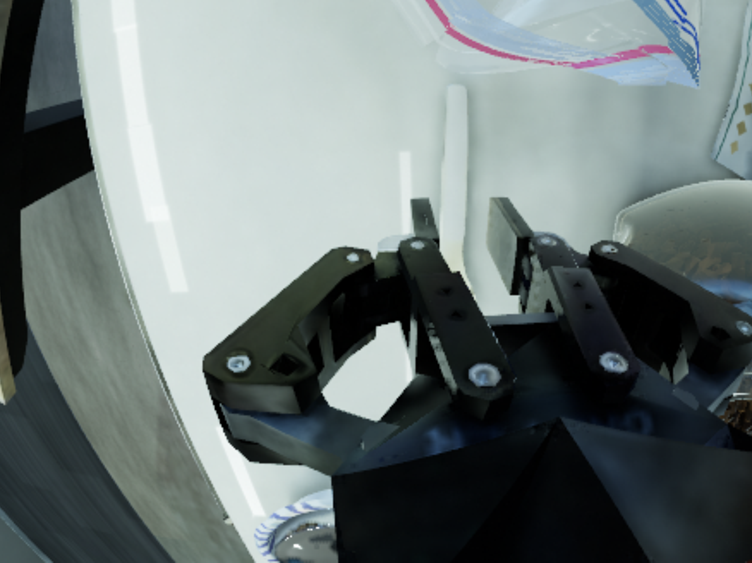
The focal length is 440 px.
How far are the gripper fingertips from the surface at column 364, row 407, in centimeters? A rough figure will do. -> 17
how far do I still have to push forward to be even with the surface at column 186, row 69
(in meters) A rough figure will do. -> 0.06
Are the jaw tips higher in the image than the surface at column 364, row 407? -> yes
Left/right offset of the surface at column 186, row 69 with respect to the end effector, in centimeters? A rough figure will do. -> 13 to the left
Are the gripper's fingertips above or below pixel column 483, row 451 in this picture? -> above
